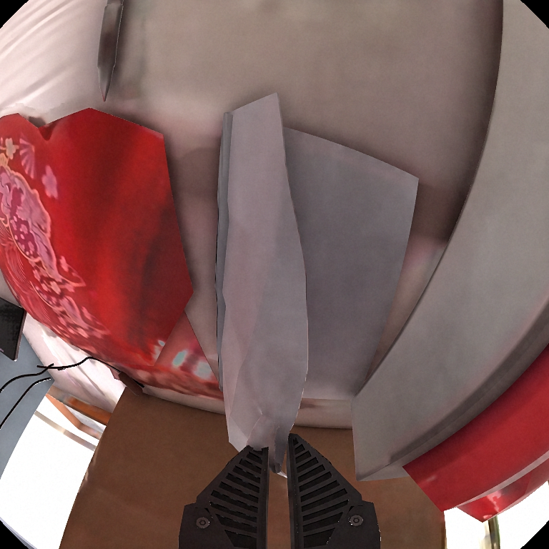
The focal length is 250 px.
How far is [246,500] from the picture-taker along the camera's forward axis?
0.066m

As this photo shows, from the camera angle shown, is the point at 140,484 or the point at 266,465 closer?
the point at 266,465

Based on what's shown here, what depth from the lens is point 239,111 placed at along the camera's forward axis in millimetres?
92

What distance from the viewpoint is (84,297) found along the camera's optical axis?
0.171 meters

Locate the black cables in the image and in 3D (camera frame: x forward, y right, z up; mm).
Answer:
[131,385], at (231, -158, -123)

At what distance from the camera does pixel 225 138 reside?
0.104m

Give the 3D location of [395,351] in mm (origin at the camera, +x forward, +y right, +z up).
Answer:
(149, 80, -51)

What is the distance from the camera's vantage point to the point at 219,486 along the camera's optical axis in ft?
0.234

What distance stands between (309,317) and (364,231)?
0.063 m

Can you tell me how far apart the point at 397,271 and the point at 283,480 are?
8.89 inches

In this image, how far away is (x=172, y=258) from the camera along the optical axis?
144 mm

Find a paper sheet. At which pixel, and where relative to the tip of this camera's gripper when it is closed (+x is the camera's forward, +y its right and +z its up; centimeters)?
(324, 274), offset (3.7, 2.6, 8.6)

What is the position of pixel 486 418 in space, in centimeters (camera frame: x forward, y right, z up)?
(7.2, 9.5, -6.5)

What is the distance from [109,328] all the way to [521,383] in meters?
0.277

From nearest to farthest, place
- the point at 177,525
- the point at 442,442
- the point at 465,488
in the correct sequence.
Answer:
1. the point at 465,488
2. the point at 442,442
3. the point at 177,525

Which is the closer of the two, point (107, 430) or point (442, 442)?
point (442, 442)

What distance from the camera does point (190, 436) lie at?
0.734 feet

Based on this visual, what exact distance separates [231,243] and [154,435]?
23.6 cm

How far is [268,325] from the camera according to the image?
0.321 feet

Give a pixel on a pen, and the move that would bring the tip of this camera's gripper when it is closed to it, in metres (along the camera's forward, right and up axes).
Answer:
(105, 68), offset (-0.022, -0.090, 0.193)
